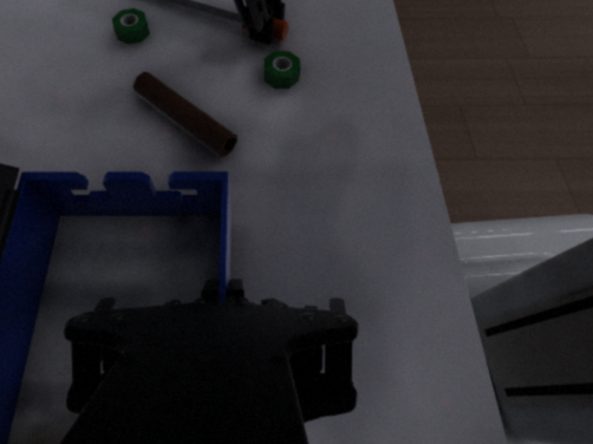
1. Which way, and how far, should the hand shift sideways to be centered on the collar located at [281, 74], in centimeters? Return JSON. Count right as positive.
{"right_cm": 3.6}
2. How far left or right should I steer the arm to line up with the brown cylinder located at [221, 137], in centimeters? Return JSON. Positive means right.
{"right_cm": -0.6}
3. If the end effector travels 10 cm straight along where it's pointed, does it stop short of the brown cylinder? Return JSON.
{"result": false}
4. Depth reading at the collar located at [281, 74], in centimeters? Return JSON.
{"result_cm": 28.1}
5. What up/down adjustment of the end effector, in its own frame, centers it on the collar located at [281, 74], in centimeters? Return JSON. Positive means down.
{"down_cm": -13.0}
